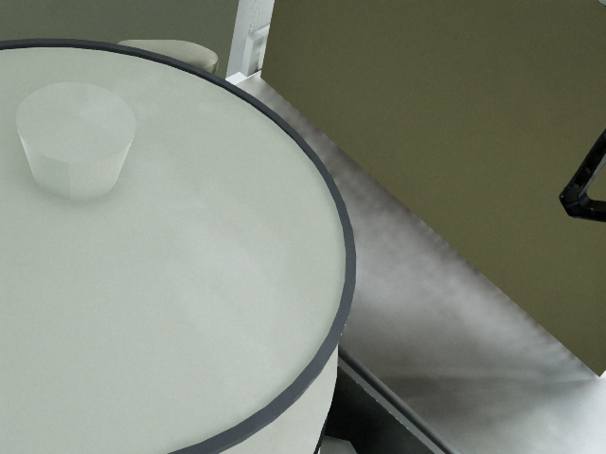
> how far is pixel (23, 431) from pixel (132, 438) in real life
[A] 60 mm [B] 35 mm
B
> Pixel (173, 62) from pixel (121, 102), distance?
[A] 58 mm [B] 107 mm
B
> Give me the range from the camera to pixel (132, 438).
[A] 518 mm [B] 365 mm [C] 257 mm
B
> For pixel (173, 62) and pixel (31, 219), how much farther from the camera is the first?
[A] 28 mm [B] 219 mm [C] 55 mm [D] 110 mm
D
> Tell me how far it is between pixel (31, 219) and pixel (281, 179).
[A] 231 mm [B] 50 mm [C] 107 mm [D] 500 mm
C
